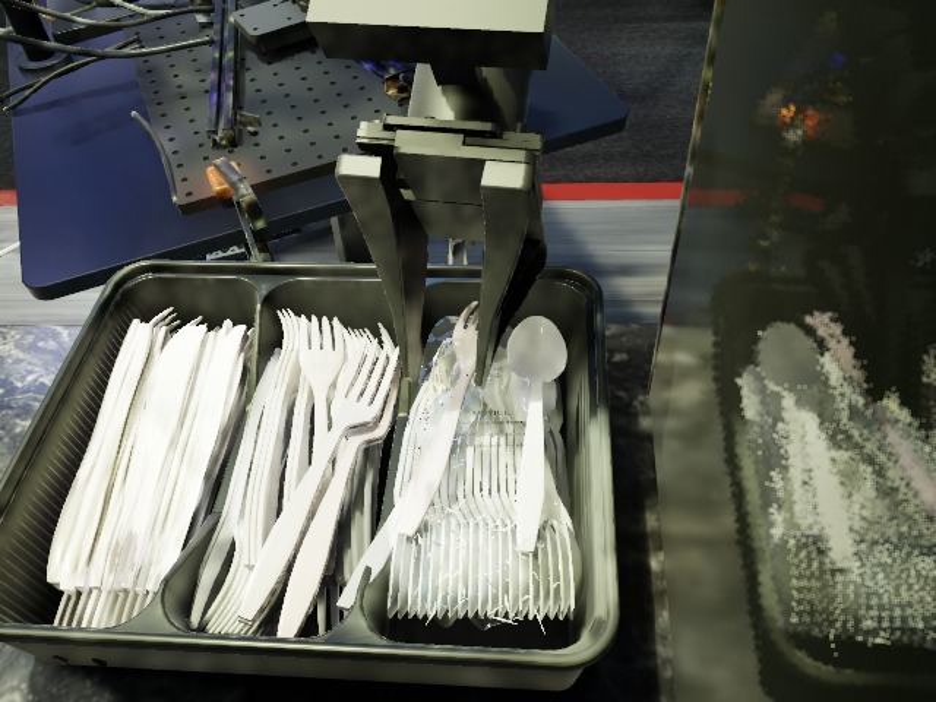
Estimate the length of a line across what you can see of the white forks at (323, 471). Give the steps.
True span ~ 17.1 cm
Opposite edges: (249, 625), (386, 343)
Span in pixels = sqrt((386 - 249)**2 + (625 - 343)**2) = 314 px
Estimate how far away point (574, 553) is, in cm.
38.3
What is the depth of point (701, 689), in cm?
32.3
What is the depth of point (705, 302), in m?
0.338
